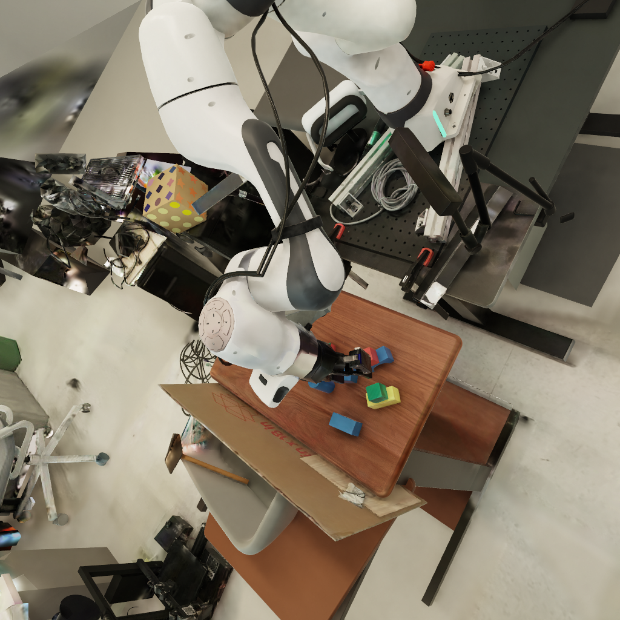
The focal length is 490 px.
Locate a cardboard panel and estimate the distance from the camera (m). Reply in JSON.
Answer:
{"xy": [277, 463], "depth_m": 0.987}

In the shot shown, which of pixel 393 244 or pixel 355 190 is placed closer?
pixel 393 244

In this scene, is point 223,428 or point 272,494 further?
point 272,494

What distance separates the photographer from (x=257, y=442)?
105.1cm

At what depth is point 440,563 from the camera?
1493 millimetres

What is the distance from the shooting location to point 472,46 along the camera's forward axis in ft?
3.963

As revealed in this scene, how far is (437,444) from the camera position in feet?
5.298

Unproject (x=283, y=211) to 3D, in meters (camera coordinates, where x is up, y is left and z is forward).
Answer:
(0.123, 0.033, 0.615)

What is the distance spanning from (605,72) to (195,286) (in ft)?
5.641

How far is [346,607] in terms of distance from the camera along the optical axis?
42.12 inches

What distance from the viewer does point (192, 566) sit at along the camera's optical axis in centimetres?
196.8

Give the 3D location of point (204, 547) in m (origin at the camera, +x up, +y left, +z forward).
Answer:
(-0.976, 0.434, 2.021)

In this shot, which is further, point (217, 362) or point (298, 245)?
point (217, 362)

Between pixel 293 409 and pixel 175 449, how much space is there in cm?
37.2

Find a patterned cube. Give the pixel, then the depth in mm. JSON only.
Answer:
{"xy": [176, 190], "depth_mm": 2001}

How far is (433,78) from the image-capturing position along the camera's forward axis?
1.051 meters

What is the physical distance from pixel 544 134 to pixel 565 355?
29.14 inches

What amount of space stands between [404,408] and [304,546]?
44.8 cm

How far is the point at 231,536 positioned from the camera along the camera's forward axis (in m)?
1.076
